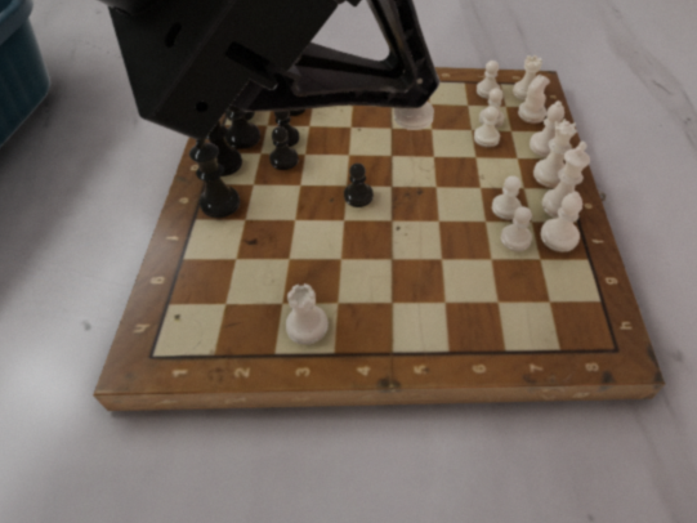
Depth comparison of the spot at pixel (295, 246) and the spot at pixel (169, 74): the farther is the spot at pixel (295, 246).
Measured from the camera, the spot at pixel (568, 332) is 24.0 centimeters away.
The distance from the camera to the spot at pixel (334, 75) is 17.5 centimeters.
The camera is separated from the spot at pixel (298, 180) by 30.7 centimeters.
Between the spot at pixel (182, 50) and the spot at pixel (540, 360), the greater distance from the camera belongs to the spot at pixel (540, 360).
